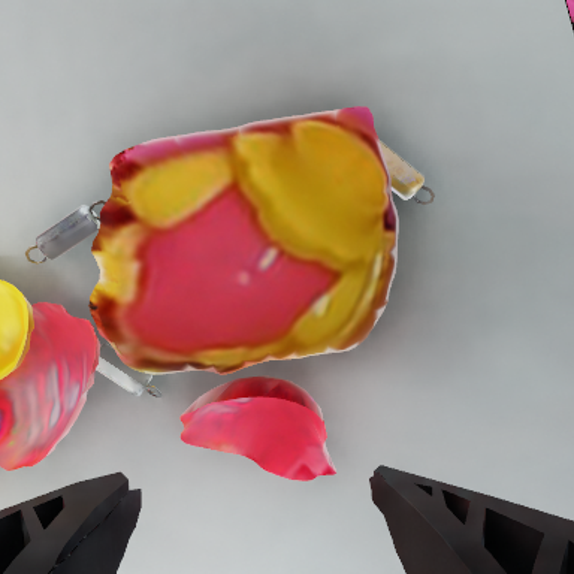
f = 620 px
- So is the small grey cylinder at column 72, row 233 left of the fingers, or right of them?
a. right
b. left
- b
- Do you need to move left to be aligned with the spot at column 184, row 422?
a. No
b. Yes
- b
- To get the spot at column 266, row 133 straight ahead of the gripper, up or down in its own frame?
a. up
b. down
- a
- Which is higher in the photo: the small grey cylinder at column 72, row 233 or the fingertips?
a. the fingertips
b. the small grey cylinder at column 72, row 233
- b
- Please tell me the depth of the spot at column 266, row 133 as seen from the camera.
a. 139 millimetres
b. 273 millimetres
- a
